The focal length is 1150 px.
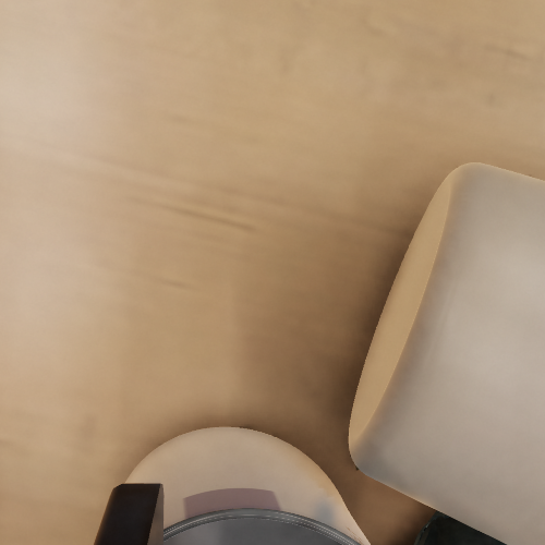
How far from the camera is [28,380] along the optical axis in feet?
1.069

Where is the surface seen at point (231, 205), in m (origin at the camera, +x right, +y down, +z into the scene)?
(-0.011, -0.019, 0.322)

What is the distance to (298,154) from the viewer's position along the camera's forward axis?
0.321 meters

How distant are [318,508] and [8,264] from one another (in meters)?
0.119

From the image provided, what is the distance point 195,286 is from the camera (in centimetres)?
32.5

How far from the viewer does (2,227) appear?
1.048 ft

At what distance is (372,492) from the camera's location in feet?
1.103

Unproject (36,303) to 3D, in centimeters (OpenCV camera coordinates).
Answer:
(-6.6, 0.9, 32.3)

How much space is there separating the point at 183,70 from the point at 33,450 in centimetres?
11.5

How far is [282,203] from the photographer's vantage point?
323mm

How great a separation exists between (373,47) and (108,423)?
12.9 cm

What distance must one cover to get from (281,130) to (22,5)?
79mm

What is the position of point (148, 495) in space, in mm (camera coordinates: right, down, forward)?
(-15, 27, 143)

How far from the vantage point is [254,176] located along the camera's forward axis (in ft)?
1.055

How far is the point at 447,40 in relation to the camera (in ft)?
1.047

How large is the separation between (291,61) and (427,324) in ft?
0.333

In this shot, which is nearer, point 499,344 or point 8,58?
point 499,344

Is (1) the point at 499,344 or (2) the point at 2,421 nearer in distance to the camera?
(1) the point at 499,344

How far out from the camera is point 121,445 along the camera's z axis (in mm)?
330

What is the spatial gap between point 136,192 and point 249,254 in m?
0.036
